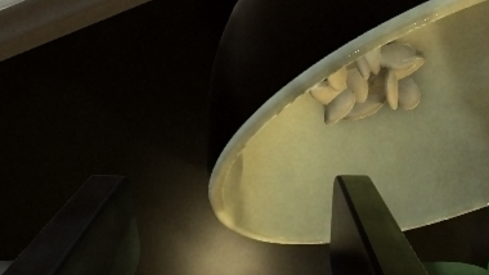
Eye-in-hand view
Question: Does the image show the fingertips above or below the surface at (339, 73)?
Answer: below

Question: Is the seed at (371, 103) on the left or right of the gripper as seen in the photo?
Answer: right

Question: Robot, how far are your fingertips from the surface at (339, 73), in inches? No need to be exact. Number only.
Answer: 3

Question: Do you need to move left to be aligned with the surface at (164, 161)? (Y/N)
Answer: Y

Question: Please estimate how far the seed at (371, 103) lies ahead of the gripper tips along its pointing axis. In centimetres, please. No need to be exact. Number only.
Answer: 7

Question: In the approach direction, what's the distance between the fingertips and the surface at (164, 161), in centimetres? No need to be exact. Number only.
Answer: 7

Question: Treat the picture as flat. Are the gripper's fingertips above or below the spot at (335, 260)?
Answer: above

